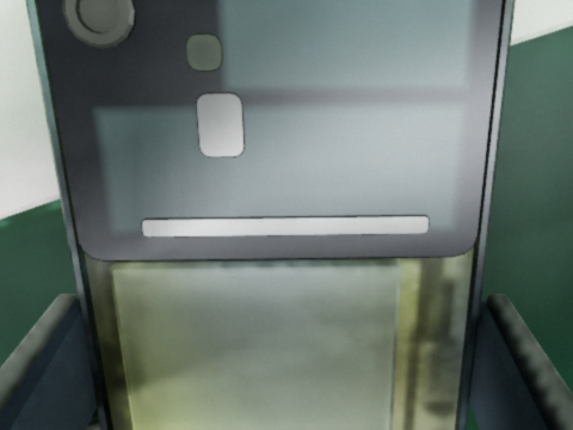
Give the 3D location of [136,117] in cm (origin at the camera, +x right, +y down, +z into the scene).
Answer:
(-2.5, -1.6, 8.7)

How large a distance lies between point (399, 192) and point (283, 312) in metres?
0.032

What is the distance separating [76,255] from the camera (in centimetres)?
9.5

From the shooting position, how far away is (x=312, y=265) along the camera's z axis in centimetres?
9.5

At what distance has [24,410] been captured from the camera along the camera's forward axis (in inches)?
3.14

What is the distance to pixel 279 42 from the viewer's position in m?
0.083

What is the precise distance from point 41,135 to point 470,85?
0.111m

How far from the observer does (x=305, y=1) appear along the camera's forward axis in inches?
3.17

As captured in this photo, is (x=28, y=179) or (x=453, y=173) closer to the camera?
(x=453, y=173)

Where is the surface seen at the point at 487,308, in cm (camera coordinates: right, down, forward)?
(4.0, 1.8, 9.9)

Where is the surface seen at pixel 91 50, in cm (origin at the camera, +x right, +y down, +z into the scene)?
(-3.1, -2.6, 8.4)

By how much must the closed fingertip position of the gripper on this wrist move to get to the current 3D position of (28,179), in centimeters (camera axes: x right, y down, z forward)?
(-7.1, -3.6, 3.6)

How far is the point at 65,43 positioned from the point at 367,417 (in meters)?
0.090

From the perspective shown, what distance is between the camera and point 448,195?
90 mm

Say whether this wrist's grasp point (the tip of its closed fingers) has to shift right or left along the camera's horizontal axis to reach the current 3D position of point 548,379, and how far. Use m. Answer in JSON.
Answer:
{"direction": "right", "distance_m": 0.043}

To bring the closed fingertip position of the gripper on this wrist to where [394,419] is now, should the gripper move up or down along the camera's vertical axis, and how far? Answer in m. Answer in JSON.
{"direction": "down", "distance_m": 0.018}

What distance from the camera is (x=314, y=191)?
9.1 cm

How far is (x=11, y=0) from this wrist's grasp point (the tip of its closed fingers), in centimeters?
10.5

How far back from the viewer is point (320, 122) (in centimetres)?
8.7

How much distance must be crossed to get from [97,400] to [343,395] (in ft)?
0.164

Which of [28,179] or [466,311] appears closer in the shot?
[466,311]

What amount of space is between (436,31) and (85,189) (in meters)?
0.065

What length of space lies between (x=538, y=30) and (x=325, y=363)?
9.2 cm

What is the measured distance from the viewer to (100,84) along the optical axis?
8.6 centimetres

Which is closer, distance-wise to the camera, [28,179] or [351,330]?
[351,330]
